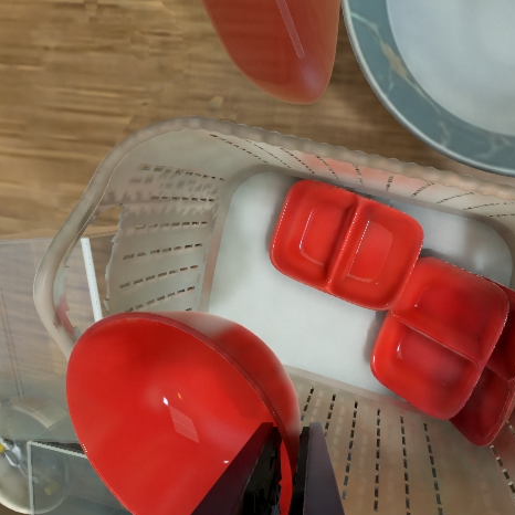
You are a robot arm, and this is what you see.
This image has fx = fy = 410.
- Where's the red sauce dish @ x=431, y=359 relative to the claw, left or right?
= right
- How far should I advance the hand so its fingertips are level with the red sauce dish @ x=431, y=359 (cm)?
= 12.9
